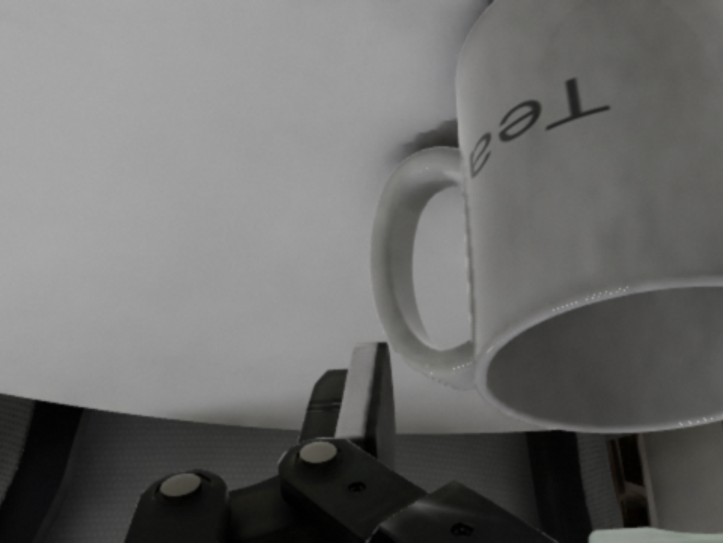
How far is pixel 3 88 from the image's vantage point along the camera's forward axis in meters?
0.241

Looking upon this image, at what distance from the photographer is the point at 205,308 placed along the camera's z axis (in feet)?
1.169

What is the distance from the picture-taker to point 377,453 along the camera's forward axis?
0.397 feet

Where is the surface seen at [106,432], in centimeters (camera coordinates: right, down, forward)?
(-16.6, 10.4, 52.6)

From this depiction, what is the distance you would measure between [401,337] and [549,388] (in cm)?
4.2

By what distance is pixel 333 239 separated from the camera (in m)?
0.306

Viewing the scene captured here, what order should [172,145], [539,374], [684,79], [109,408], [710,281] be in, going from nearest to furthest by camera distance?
1. [710,281]
2. [684,79]
3. [539,374]
4. [172,145]
5. [109,408]

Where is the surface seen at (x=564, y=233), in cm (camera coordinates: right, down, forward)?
(4.0, -0.8, 15.5)

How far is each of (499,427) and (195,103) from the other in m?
0.311

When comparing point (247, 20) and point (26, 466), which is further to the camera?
point (26, 466)

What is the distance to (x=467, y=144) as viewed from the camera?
0.650 ft

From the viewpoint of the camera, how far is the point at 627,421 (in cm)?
20.7

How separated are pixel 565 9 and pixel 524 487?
43.3cm

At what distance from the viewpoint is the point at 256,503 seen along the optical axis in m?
0.114

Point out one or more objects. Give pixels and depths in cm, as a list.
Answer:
- white mug [600, 133]: 16.1 cm

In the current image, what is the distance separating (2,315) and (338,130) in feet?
0.660

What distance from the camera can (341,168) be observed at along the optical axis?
269 mm

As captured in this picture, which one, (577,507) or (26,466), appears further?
(577,507)
